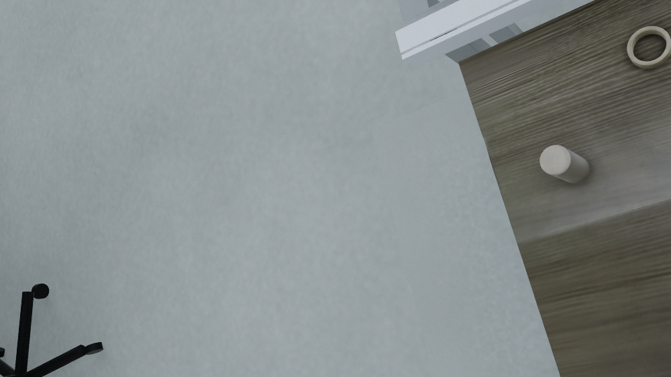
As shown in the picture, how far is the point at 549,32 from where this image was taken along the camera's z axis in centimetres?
71.2

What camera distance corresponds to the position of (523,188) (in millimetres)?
714

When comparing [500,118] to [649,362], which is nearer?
[649,362]

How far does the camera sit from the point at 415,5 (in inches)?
33.77

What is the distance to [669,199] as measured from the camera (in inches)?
24.95

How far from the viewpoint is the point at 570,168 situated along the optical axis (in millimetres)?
609

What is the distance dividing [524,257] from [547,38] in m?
0.247

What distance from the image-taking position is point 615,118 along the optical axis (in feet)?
2.190

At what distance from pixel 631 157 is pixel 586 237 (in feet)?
0.308

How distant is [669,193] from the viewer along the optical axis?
634 millimetres

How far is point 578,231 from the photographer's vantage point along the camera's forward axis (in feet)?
2.224

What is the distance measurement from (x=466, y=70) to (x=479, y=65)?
16mm

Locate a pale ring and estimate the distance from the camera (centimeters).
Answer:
[665, 56], 63.4 centimeters

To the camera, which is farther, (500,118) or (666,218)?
(500,118)

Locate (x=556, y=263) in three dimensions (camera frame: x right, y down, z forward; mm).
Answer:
(242, 81, 687)

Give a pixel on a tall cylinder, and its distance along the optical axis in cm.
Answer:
(570,162), 60.2 cm

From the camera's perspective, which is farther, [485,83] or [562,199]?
[485,83]

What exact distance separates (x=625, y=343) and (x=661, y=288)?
0.066 meters

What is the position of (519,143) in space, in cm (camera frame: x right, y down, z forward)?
(21.1, -5.1, 72.0)
